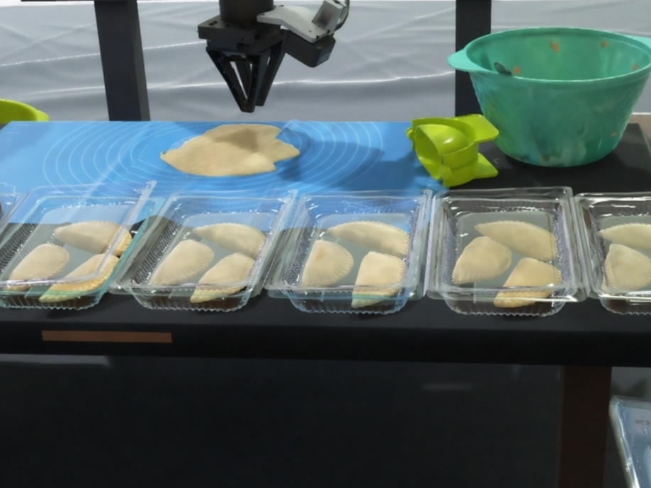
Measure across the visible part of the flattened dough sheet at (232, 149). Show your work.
Real size: about 14.0 cm
Endpoints: (162, 152), (296, 148)
Size in pixels = sqrt((296 - 162)^2 + (152 - 148)^2) = 134 px
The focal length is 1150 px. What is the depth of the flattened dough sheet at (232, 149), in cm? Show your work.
Distance = focal length * real size / size in pixels = 1150 * 14.0 / 134 = 120.1 cm
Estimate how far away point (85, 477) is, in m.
1.092
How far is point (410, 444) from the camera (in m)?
1.118
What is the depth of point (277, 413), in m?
1.172
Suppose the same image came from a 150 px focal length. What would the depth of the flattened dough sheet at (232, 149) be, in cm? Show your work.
Distance = focal length * real size / size in pixels = 150 * 14.0 / 134 = 15.7 cm
